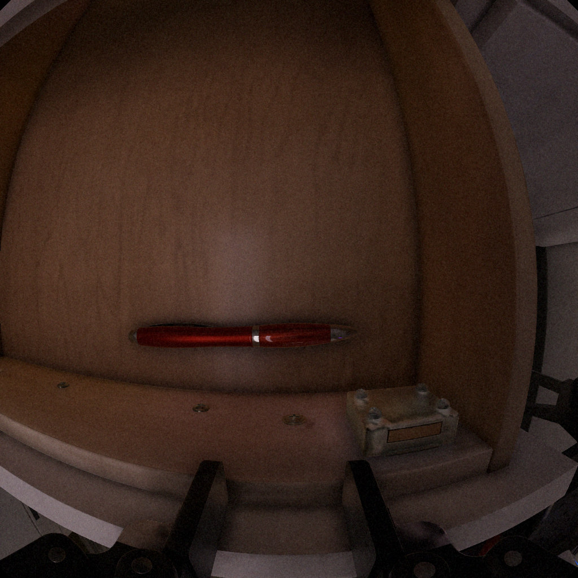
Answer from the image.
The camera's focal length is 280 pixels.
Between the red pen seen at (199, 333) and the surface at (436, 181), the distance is 15 centimetres.
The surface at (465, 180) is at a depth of 10 centimetres.
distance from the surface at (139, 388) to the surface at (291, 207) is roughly 15 centimetres
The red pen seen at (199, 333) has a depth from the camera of 14 centimetres.
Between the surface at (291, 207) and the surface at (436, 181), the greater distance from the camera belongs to the surface at (291, 207).
